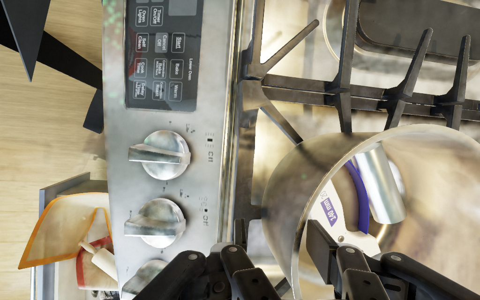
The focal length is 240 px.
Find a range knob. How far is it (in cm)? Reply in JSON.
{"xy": [170, 161], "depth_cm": 22.1}
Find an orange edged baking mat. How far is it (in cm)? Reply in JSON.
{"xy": [63, 237], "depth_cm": 80.1}
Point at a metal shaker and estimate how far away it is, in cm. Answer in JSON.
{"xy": [383, 197], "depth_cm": 23.3}
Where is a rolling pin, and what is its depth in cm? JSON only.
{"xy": [105, 258], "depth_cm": 87.5}
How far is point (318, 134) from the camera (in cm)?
33.3
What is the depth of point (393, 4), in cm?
30.2
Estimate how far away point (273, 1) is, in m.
0.306
